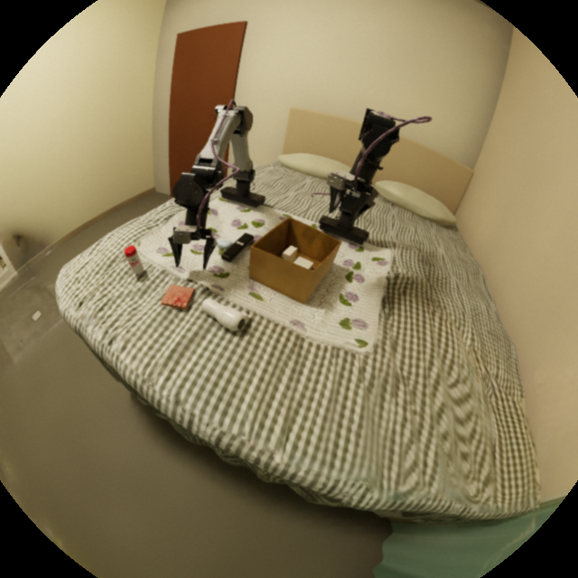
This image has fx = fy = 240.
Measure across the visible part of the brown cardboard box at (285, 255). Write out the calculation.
Real size ≈ 22.0 cm
Endpoints: (256, 241), (325, 274)
Apparent size = √((325 − 256)² + (274 − 241)²) = 76 px
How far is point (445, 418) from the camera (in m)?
0.398
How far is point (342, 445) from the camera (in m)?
0.359
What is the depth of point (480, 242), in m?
1.092
